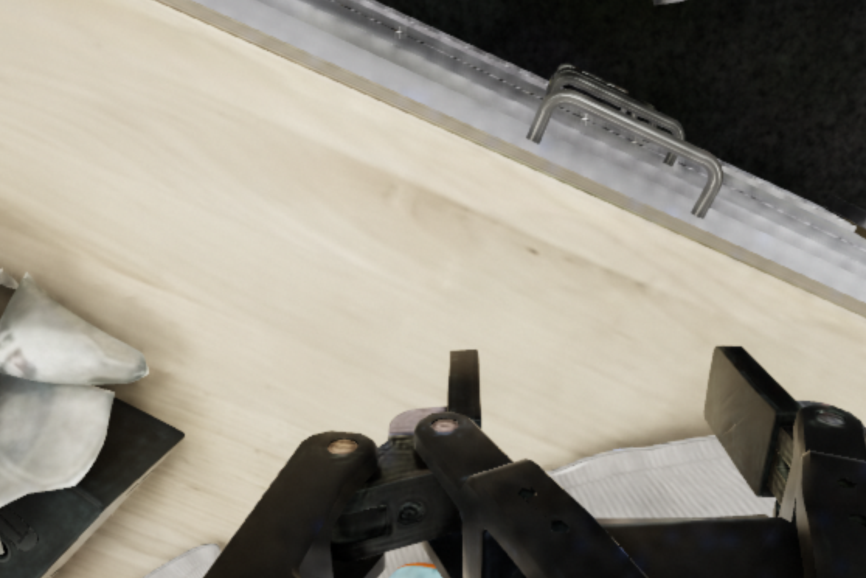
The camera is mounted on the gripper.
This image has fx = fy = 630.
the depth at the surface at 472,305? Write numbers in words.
Two hundred sixty-four millimetres
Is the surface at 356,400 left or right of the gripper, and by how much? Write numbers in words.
Eighty-four millimetres to the left
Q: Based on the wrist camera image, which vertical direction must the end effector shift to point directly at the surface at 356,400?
Down
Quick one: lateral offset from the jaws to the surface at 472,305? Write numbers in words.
Thirty millimetres to the left
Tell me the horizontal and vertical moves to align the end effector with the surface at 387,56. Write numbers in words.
Seventy-nine millimetres to the left / eighty millimetres up
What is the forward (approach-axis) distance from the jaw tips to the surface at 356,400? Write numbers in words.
One hundred seven millimetres
